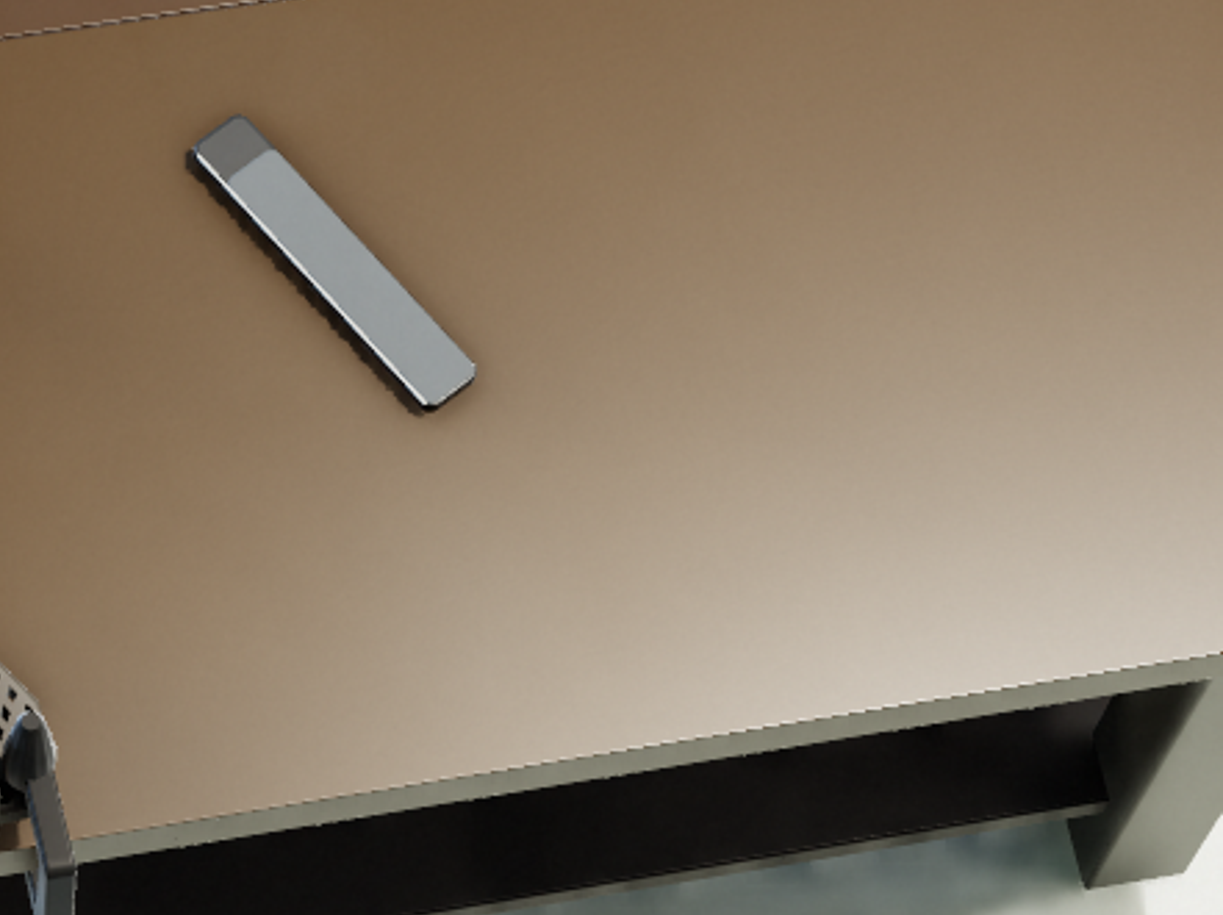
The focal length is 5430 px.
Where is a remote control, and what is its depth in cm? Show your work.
Position in the image: (386, 311)
Edges: (212, 130), (456, 396)
Apparent span = √((456 - 212)² + (396 - 130)²) = 361 px
Physical span ≈ 16.8 cm
Depth = focal length · physical span / apparent span = 5430 · 16.8 / 361 = 252.7 cm
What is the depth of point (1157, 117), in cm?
250.0
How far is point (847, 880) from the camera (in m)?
2.766
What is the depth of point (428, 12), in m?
2.497
